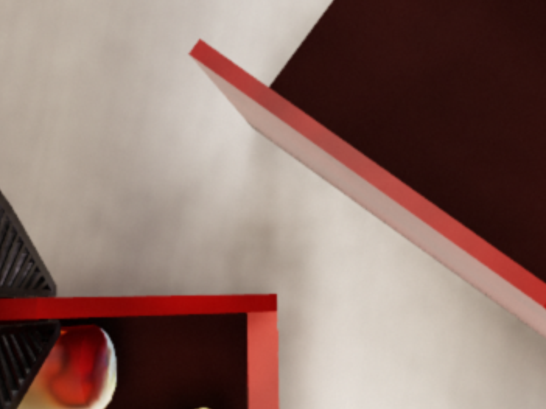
From this vantage point, how far off is the point at (459, 342)? A rough figure will do. Reply in plain English.
The camera is 0.24 m from the point at (459, 342).
distance from camera to the point at (61, 19)? A rough figure will do. Reply in plain English.
Somewhere near 0.27 m.
How far do you reckon the point at (114, 227) is from the point at (148, 47)? A rough figure will do. Reply in plain English.
Around 0.06 m, point to point.
Give me the direct distance from the point at (478, 36) to the point at (61, 19). A rough figure will do. Reply in plain English.
Close to 0.13 m.
what depth is the point at (161, 366) at
A rough figure will do. Reply in plain English.
The depth is 0.22 m.
